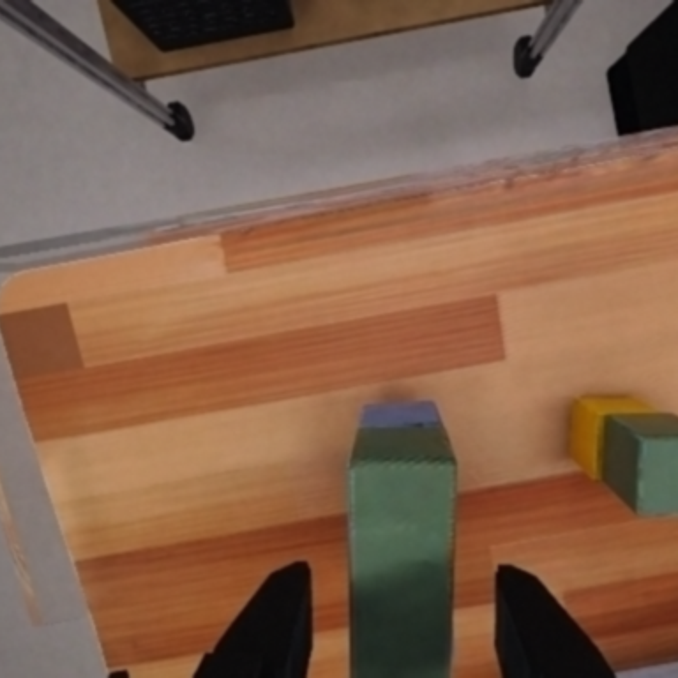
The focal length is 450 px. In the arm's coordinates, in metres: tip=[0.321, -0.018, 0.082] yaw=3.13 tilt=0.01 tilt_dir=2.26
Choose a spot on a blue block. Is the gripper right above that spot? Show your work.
Blue block: at (412, 412)
Where the gripper would land: (400, 552)
Gap right in the picture ≈ 0.004 m
Gap up in the picture ≈ 0.046 m
Picture right, in the arm's axes = (cos(yaw), sin(yaw)) = (cos(3.13), sin(3.13)) = (-1.000, 0.012)
Picture up, in the arm's axes = (-sin(yaw), cos(yaw)) = (-0.012, -1.000)
Move = gap right × picture right + gap up × picture up = 0.004 × (-1.000, 0.012) + 0.046 × (-0.012, -1.000) = (-0.005, -0.046) m
Target = tip + move = (0.321, -0.018) + (-0.005, -0.046) = (0.316, -0.064) m
Length of the move = √((-0.005)² + (-0.046)²) = 0.046 m
Lined up (within 0.02 m)? 0.046 ≥ 0.02, so no
